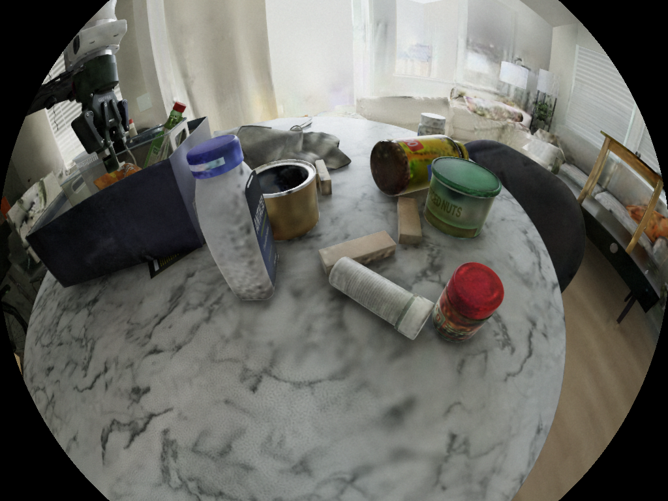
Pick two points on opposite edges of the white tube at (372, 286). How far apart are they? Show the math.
Physical size ≈ 2.8 cm
Edge pixels: (361, 304), (379, 275)
Size in pixels = √((379 − 361)² + (304 − 275)²) = 34 px
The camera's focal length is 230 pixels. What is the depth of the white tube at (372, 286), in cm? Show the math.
Distance from the camera = focal length × physical size ÷ size in pixels = 230 × 2.8 ÷ 34 = 18.9 cm
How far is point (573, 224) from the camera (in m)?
0.257
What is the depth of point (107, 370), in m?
0.136
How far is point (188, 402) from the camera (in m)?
0.133
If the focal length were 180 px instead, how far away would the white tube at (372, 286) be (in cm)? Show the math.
Distance from the camera = focal length × physical size ÷ size in pixels = 180 × 2.8 ÷ 34 = 14.8 cm
